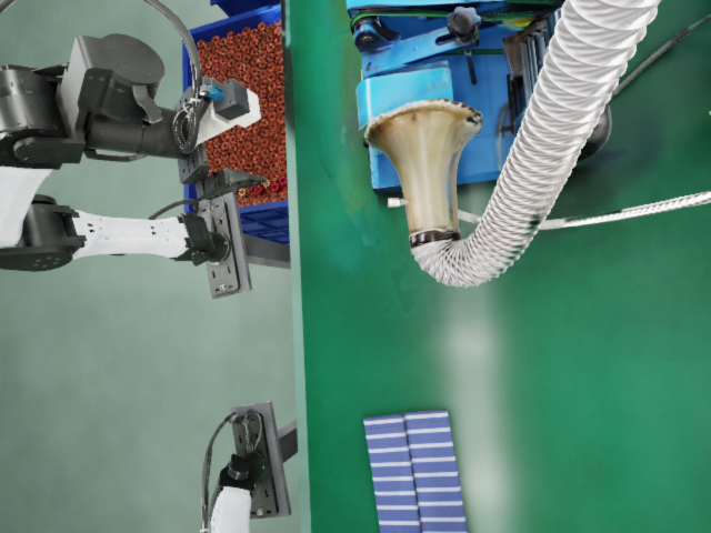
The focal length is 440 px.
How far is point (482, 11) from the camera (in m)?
0.690
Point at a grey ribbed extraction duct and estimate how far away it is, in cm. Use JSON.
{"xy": [540, 153], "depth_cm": 47.0}
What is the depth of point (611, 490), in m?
0.705
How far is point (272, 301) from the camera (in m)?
1.765
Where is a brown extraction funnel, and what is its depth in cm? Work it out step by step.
Position in the image: (414, 139)
Edges: (414, 101), (462, 237)
Apparent size = sqrt((462 - 414)**2 + (237 - 101)**2) = 144 px
True size ~ 20.6 cm
Distance from the camera = focal length * true size / apparent size = 440 * 20.6 / 144 = 62.9 cm
